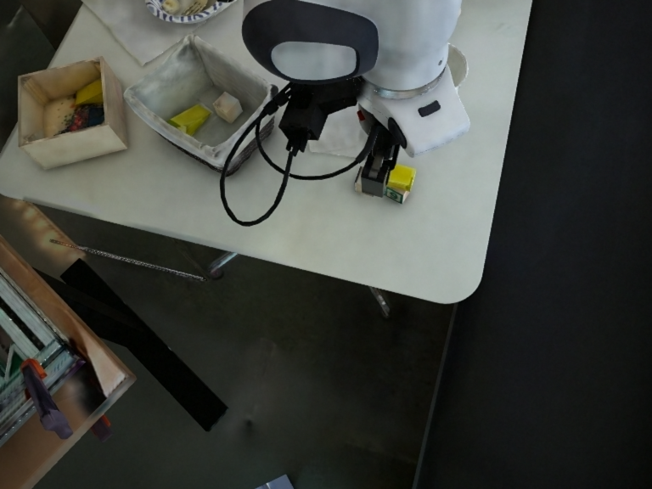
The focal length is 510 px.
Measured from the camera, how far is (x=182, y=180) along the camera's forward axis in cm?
76.3

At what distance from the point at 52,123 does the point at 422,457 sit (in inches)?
32.45

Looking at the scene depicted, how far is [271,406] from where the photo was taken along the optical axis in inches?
52.65

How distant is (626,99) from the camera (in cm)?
105.0

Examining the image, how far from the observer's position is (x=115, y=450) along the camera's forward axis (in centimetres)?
132.5

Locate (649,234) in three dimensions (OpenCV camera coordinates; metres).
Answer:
(0.603, -0.018, 0.942)

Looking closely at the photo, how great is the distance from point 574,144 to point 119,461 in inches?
52.12

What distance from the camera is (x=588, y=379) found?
0.857 meters

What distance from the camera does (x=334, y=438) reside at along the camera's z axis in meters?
1.298

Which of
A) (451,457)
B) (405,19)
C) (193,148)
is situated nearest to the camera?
(405,19)

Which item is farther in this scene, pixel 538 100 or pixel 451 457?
pixel 538 100

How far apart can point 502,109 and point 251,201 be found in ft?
1.319

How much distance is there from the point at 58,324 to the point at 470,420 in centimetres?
65.6

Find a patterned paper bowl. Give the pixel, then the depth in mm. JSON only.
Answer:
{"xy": [171, 18], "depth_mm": 825}

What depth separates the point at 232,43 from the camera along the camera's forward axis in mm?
848

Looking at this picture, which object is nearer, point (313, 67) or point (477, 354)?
point (313, 67)

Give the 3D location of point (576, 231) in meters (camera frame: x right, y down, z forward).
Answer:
(0.474, -0.025, 0.956)

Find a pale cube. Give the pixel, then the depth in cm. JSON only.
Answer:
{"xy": [228, 109], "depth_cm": 75.7}

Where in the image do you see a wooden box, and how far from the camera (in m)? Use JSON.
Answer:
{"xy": [56, 89], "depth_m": 0.810}

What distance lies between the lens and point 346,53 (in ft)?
1.302
